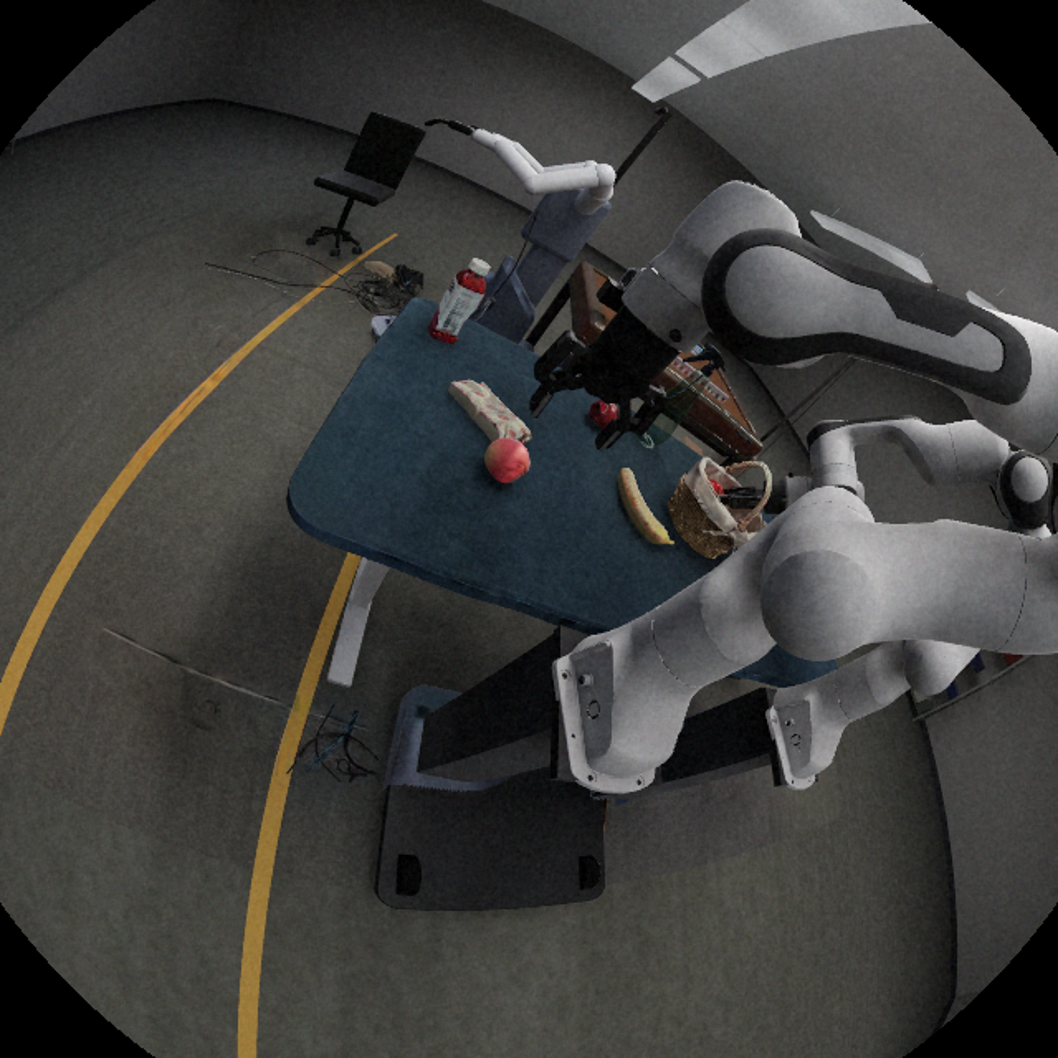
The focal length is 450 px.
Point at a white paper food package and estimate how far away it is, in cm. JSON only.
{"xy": [498, 419], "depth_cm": 74.1}
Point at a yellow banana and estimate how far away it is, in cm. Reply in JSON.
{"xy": [633, 508], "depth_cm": 82.4}
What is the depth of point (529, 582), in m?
0.617
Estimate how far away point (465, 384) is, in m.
0.764
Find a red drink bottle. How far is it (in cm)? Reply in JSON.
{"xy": [447, 313], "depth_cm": 80.5}
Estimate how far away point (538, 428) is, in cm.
85.3
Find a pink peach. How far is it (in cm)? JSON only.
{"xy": [506, 467], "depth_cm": 65.9}
